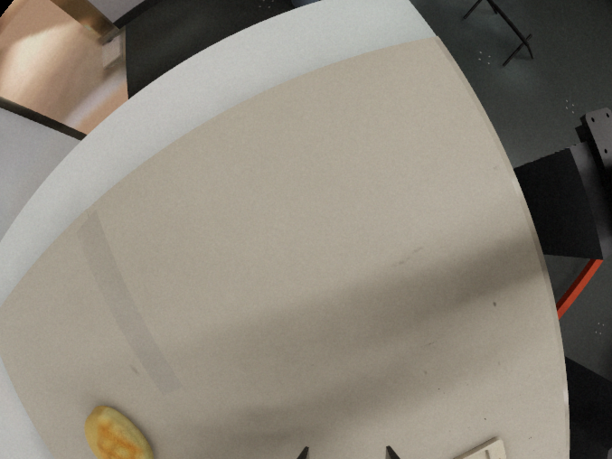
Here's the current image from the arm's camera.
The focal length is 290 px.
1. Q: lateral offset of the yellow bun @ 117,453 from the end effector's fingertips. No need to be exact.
0.25 m to the left.
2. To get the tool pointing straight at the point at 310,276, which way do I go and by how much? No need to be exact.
Shift 0.03 m to the left and 0.13 m up.
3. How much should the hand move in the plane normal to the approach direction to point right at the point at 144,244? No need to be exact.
In the tool frame, pointing the fingers straight at the point at 144,244 calls for a shift of 0.19 m to the left and 0.16 m up.
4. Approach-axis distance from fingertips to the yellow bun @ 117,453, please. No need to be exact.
The yellow bun @ 117,453 is 0.04 m ahead.
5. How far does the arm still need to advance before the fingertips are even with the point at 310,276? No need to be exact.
Close to 0.04 m.
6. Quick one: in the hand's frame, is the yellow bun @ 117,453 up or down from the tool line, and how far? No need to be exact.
In the end effector's frame, the vertical correction needed to align with the yellow bun @ 117,453 is 0.07 m down.
